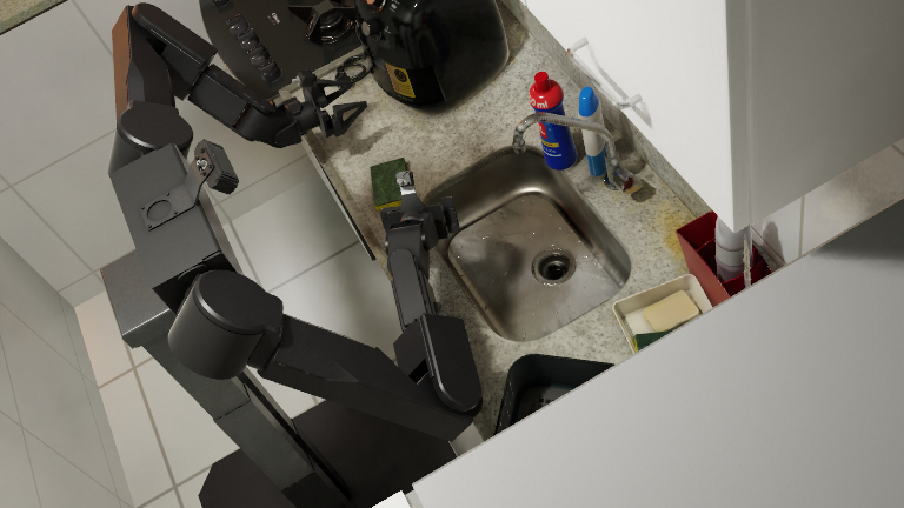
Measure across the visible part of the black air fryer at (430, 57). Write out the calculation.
True span ≈ 28.2 cm
Endpoints: (380, 57), (508, 57)
Apparent span = 508 - 380 = 128 px
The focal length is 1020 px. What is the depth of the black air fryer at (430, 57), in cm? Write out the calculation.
Depth = focal length · true span / apparent span = 1020 · 28.2 / 128 = 224.7 cm
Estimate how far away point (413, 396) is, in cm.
151.0
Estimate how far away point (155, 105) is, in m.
1.702
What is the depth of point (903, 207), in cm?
89.9
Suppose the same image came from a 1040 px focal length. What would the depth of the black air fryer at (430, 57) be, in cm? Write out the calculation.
Depth = focal length · true span / apparent span = 1040 · 28.2 / 128 = 229.1 cm
